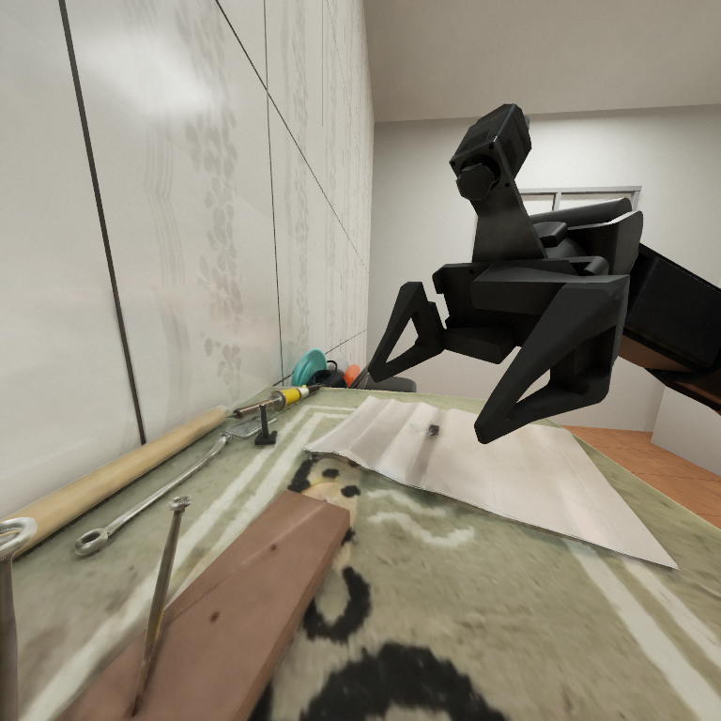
Determine the distance from the wooden dowel at column 55, row 502 to the soldering iron at column 283, row 399. Answer in centimeters. Number only.
Answer: 23.3
I want to know how far the spot at pixel column 352, row 52 is from the white sheet at column 568, row 496. Answer in centimeters. Number only.
Answer: 183.1
which one is more distant the white sheet at column 568, row 496 or the soldering iron at column 283, row 399
Answer: soldering iron
How far does the camera sit from the wooden dowel at column 55, row 502? Answer in centimeters. Number only.
Answer: 16.5
Camera distance of the spot at pixel column 293, row 462? Answer in centimeters. Number only.
Answer: 26.4
If I'm looking through this camera, how far away is the spot at pixel column 427, row 570? Answer in centimeters. Number only.
Answer: 15.8
